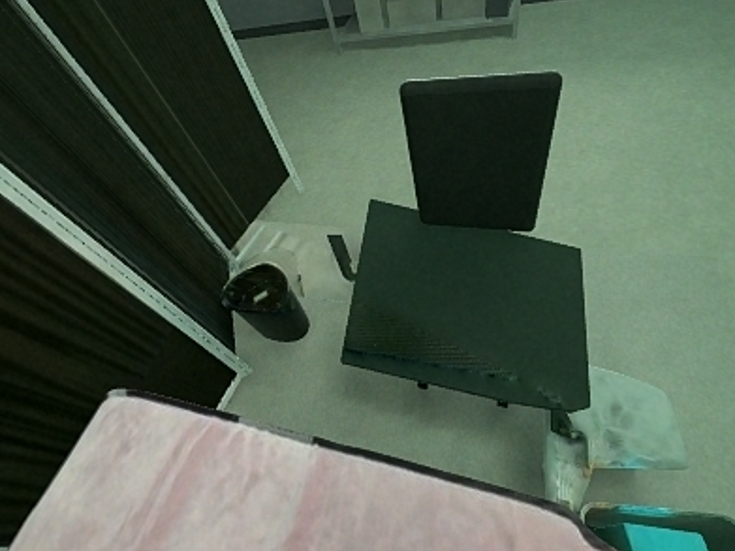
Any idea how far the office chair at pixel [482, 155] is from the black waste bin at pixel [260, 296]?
89.6 cm
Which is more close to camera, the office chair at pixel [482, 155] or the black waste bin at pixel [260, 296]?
the office chair
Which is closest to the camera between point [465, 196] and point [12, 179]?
point [12, 179]
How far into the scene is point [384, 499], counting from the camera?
47.3 cm
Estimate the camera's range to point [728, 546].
70.3 cm
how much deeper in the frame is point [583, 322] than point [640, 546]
15.4 cm
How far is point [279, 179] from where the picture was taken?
176.2 cm
